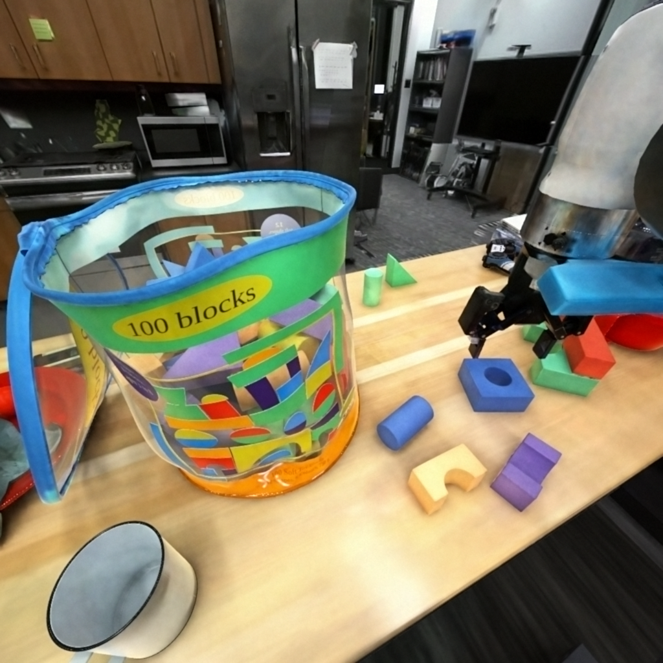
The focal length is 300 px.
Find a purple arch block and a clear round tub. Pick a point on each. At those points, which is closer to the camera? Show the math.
Purple arch block: pixel (530, 462), depth ~ 35.7 cm
Clear round tub: pixel (283, 340), depth ~ 22.2 cm
Compare the depths: 22.2 < 35.7
Answer: clear round tub
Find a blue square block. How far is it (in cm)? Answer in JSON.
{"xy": [487, 384], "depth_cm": 43.2}
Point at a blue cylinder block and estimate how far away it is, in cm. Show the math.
Pixel: (397, 421)
Edges: (382, 441), (429, 403)
Size in the image = sqrt((429 - 382)**2 + (441 - 403)**2) = 60 px
True size ~ 8.2 cm
Distance = focal length * true size / size in the image = 300 * 8.2 / 60 = 41.0 cm
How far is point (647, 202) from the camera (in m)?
0.184
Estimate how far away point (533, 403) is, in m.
0.452
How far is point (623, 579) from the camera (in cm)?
112.1
